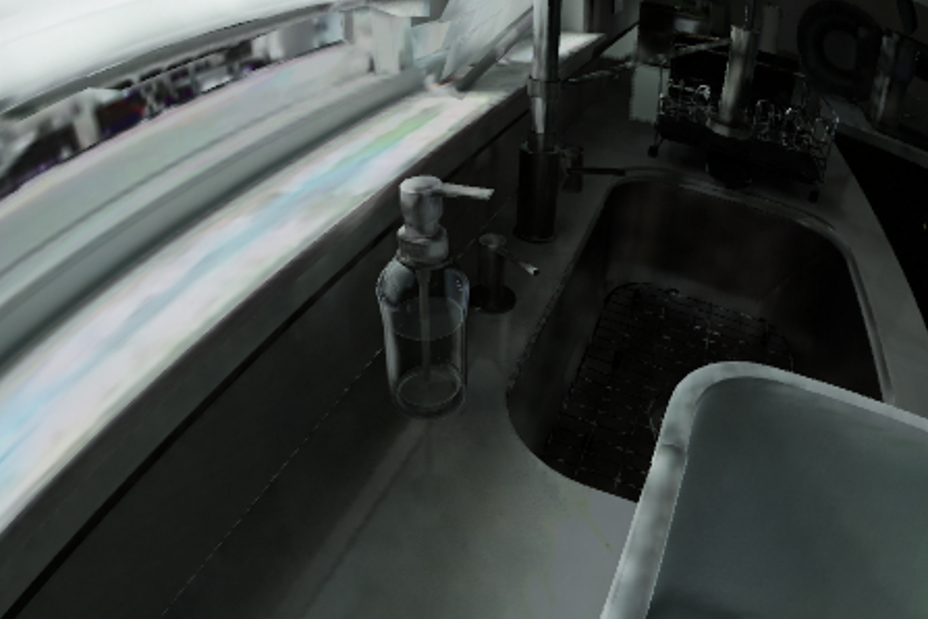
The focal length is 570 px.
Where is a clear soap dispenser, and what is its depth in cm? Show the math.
Pixel: (434, 368)
Endpoints: (378, 292), (468, 303)
Size in pixels = √((468 − 378)² + (303 − 292)²) = 91 px
True size ≈ 6.5 cm
Distance = focal length × true size ÷ size in pixels = 570 × 6.5 ÷ 91 = 40.7 cm
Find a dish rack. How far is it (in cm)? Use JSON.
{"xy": [671, 125], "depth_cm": 85.5}
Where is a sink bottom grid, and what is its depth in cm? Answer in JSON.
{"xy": [615, 362], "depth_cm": 82.0}
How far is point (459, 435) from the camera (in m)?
0.45
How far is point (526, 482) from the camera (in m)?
0.41
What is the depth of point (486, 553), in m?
0.37
